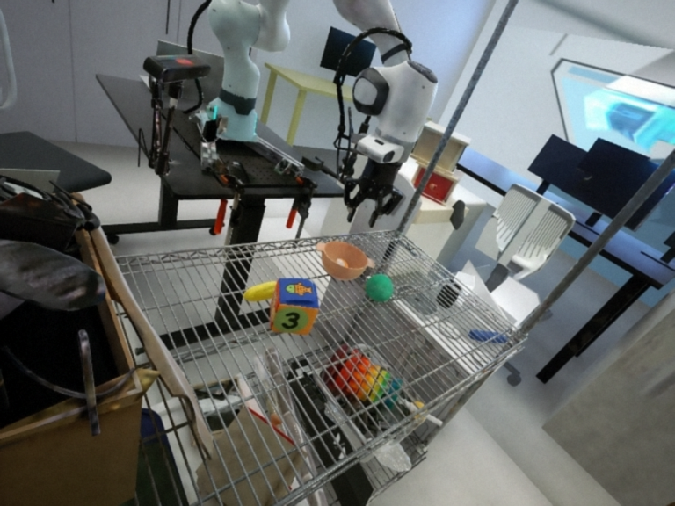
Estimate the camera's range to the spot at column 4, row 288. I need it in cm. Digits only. 28.5
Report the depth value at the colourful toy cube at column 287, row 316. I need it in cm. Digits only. 65.8
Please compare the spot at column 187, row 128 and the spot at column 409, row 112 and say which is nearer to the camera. spot at column 409, row 112
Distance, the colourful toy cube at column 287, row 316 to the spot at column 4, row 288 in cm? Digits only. 42.2
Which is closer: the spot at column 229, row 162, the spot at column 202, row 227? spot at column 229, row 162
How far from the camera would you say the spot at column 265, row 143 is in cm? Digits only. 127.8
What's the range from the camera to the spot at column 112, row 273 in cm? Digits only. 39.8
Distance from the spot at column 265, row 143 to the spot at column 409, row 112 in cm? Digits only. 72.9
